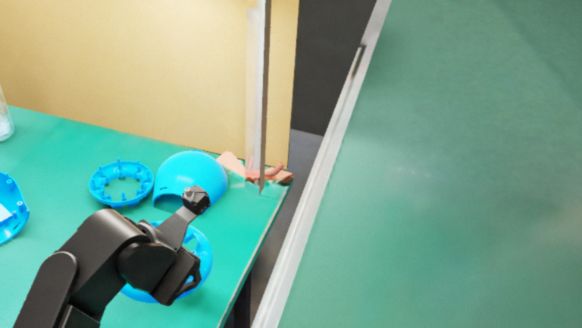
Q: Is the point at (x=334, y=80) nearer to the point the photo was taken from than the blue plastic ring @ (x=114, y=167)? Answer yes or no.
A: No
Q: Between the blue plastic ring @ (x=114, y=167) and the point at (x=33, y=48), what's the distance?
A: Roughly 0.29 m in a straight line.
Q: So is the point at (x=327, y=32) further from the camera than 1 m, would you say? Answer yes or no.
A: Yes
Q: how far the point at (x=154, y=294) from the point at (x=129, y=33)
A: My estimate is 0.53 m.
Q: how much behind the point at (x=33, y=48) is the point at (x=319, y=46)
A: 1.10 m.
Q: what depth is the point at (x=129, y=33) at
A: The depth is 1.01 m.
